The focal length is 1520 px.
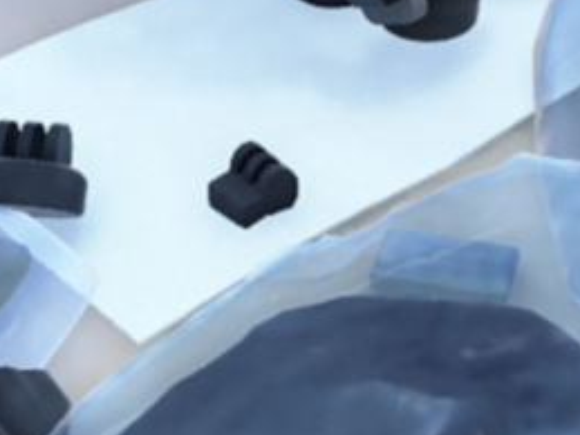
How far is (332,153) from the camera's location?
1.304 ft

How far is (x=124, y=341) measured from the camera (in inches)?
13.82

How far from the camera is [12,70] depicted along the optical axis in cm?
42.5

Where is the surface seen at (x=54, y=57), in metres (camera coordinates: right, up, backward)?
(-0.064, 0.044, -0.429)

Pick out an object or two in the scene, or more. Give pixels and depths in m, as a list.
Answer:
- small black thumb screw (14, 411): 0.309 m
- round black knob (10, 169): 0.355 m
- small black mount (238, 187): 0.375 m

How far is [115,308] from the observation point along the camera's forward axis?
356 millimetres

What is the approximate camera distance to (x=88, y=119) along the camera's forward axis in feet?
1.337

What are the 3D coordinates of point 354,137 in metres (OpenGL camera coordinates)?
(0.017, 0.021, -0.403)

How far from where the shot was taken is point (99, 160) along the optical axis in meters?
0.395

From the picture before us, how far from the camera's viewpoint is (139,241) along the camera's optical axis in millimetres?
372

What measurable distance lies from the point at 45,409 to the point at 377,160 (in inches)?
4.80

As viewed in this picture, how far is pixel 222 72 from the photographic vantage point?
1.395 feet
